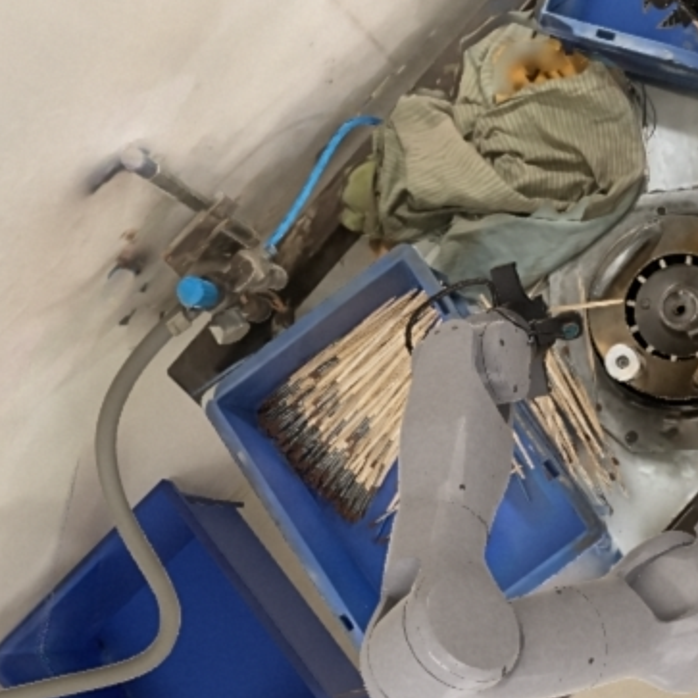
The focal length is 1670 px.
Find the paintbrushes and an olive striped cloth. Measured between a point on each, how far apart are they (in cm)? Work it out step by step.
Paintbrushes: pixel (385, 373), depth ≈ 203.0 cm
Olive striped cloth: pixel (535, 93), depth ≈ 202.3 cm
Difference across the image ≈ 38.5 cm
Depth difference = 203.0 - 202.3 = 0.7 cm
Straight-line distance = √(difference across the image² + depth difference²) = √(38.5² + 0.7²) = 38.5 cm
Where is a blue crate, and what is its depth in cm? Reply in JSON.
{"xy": [304, 523], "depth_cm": 199.1}
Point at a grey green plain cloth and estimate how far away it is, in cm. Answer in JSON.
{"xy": [529, 249], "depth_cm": 203.5}
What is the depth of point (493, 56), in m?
2.043
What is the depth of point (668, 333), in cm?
200.6
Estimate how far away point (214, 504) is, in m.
2.820
